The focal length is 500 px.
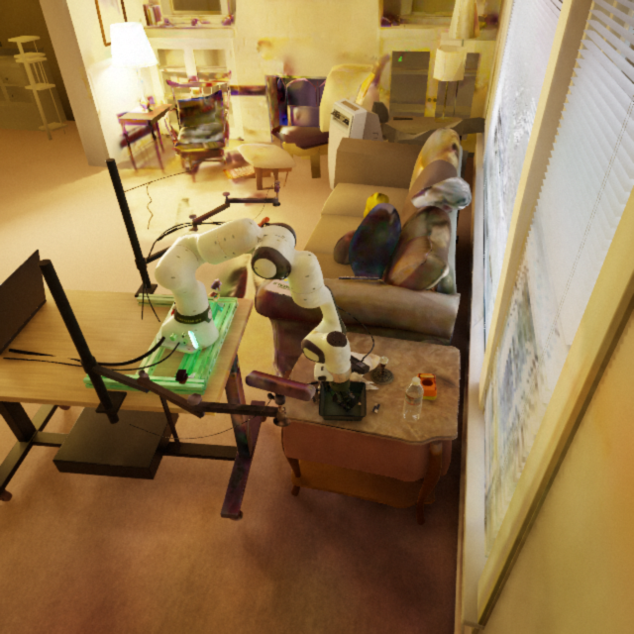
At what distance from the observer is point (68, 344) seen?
189.4 centimetres

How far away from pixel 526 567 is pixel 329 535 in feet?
3.968

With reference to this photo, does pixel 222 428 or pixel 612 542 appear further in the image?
pixel 222 428

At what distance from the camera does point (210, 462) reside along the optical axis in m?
2.395

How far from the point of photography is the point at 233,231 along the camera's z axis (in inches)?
58.35

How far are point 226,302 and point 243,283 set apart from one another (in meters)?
1.580

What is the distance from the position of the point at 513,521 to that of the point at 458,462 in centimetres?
130.3

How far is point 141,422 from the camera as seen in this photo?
232.0cm

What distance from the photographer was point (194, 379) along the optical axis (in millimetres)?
1676

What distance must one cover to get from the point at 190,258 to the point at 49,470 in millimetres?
1493

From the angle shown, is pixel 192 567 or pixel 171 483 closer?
pixel 192 567

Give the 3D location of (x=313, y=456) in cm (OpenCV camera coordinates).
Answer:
(-1.4, 55.1, 197.6)

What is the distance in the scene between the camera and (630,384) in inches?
25.56

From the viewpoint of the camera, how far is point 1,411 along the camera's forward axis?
2.224 meters

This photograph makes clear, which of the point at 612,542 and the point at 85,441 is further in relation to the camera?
the point at 85,441

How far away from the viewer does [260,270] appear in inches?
57.53

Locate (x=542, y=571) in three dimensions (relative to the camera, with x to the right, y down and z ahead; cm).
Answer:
(41.1, 46.4, 91.1)
